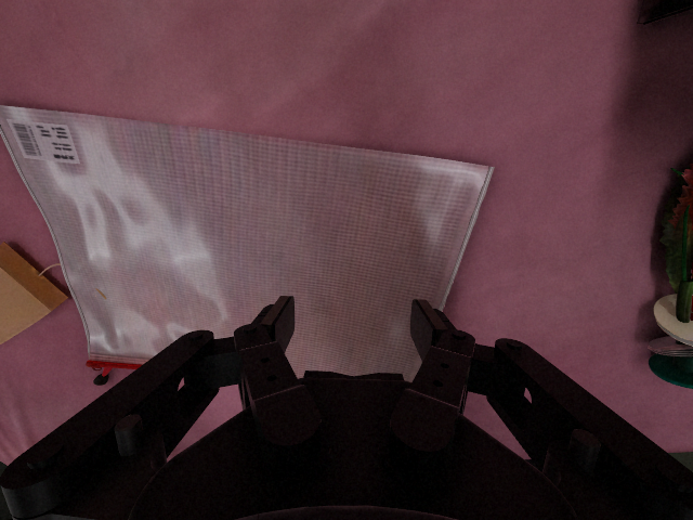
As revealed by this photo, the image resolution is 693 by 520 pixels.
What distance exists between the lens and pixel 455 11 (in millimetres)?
140

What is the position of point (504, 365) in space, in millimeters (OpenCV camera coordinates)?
(56, 37, 95)

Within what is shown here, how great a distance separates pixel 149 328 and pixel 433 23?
337 mm

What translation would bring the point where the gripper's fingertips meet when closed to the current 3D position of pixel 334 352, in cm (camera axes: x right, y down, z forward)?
(-1.5, 5.4, 9.4)

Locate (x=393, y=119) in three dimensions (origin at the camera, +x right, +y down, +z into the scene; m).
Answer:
(0.029, -0.087, 0.166)

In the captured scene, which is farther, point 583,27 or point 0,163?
point 0,163

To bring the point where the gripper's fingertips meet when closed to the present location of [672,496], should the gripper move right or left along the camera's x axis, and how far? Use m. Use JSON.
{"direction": "right", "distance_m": 0.057}

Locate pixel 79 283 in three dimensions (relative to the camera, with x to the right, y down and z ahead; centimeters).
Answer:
(-25.2, 2.2, 25.3)

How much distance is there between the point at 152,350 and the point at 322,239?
0.23m

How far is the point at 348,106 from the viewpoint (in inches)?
6.52

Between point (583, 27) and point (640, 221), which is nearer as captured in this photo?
point (583, 27)

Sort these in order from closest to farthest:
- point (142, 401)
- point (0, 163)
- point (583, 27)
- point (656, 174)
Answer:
1. point (142, 401)
2. point (583, 27)
3. point (656, 174)
4. point (0, 163)

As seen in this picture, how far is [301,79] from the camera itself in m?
0.16

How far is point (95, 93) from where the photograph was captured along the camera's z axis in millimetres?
180

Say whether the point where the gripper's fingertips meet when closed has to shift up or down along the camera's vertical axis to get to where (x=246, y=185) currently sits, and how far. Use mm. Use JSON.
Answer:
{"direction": "up", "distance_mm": 84}

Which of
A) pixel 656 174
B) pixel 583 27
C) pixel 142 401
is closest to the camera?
pixel 142 401

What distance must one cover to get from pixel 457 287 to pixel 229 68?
0.22m

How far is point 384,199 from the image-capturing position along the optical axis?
184 millimetres

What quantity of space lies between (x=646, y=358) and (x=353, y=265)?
0.25 metres

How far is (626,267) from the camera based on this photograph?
0.19 metres

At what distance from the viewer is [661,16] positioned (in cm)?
12.4

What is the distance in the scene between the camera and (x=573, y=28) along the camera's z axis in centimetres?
13.8

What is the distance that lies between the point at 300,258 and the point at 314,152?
3.11 inches

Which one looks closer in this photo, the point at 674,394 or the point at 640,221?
the point at 640,221

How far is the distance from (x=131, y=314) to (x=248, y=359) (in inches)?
10.33

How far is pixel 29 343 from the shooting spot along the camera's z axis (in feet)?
1.04

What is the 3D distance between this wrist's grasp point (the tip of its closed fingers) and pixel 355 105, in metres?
0.13
